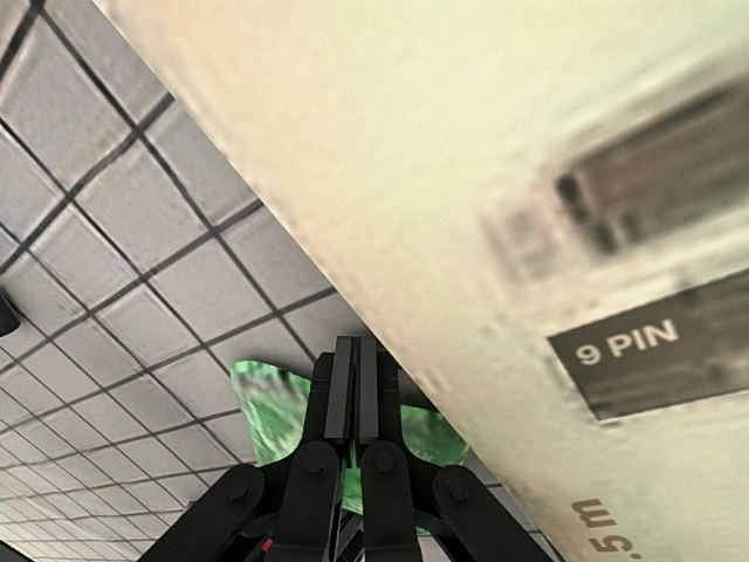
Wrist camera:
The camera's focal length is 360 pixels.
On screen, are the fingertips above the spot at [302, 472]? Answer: Yes.
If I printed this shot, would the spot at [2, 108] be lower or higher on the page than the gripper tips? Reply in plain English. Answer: In the shot, the spot at [2, 108] appears higher than the gripper tips.
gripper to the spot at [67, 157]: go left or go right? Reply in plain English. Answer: To center on the spot at [67, 157], the arm must translate left.
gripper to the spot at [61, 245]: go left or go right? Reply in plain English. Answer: To center on the spot at [61, 245], the arm must translate left.
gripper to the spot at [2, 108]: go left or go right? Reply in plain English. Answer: To center on the spot at [2, 108], the arm must translate left.
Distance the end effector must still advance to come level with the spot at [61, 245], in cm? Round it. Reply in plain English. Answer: Ignoring sideways offset, the spot at [61, 245] is ahead of the fingertips along the gripper's axis by 5 cm.
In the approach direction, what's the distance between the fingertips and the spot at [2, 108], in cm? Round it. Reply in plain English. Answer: To be level with the spot at [2, 108], the gripper must still advance 6 cm.
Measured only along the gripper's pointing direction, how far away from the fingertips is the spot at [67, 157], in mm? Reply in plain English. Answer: Only counting the approach direction, the spot at [67, 157] is forward of the fingertip plane by 50 mm.
